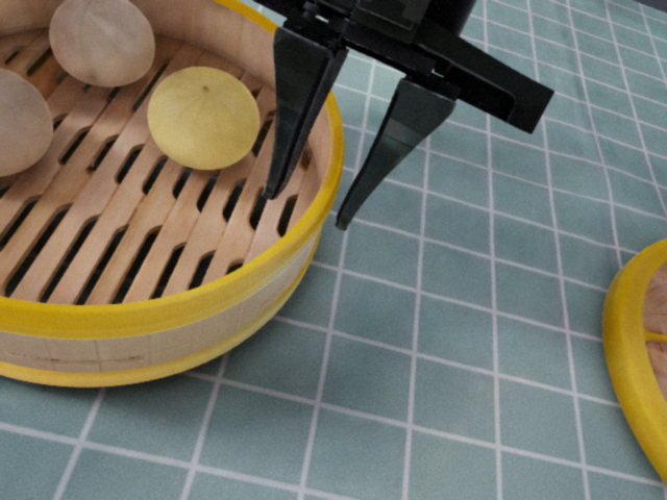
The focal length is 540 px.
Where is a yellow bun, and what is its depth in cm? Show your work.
Location: (222, 129)
Edge pixels: (147, 118), (259, 118)
Size in the image = 259 - 147 = 112 px
True size ~ 5.4 cm
Depth = focal length * true size / size in the image = 540 * 5.4 / 112 = 26.0 cm
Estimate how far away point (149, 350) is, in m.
0.219
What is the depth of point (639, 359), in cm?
30.1
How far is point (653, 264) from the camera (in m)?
0.345
